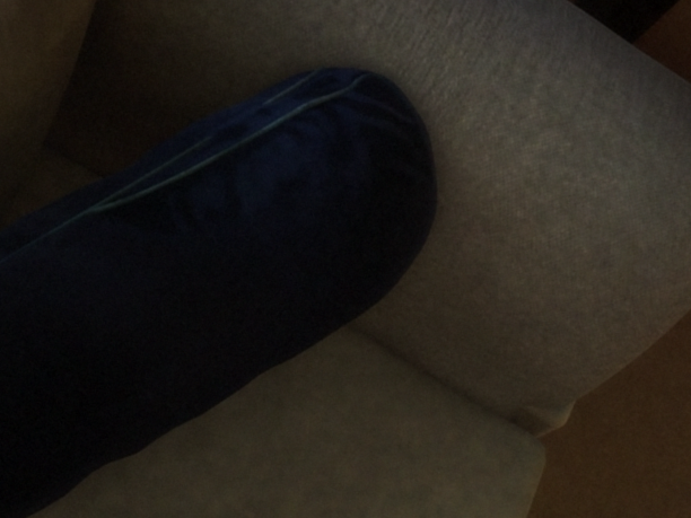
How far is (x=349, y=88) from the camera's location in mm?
1078

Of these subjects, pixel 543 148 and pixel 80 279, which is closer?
pixel 80 279

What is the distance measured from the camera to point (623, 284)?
3.868 ft

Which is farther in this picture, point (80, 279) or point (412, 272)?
point (412, 272)

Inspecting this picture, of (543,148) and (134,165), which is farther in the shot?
(543,148)

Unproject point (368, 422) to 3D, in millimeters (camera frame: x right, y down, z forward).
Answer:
(22, 156, 1270)

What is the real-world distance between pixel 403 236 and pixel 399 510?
30.6cm

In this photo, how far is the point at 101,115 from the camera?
3.973 feet

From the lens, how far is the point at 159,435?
1040mm

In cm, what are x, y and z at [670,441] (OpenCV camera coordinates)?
(46.2, 26.1, 191.8)

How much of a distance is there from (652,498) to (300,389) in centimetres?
80.5

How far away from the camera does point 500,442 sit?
1317mm

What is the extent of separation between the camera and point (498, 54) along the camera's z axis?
1.144 metres

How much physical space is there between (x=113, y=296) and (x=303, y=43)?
317mm

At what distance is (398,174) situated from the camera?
3.476 ft

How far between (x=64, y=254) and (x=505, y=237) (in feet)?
1.362

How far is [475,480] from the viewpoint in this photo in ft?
4.238
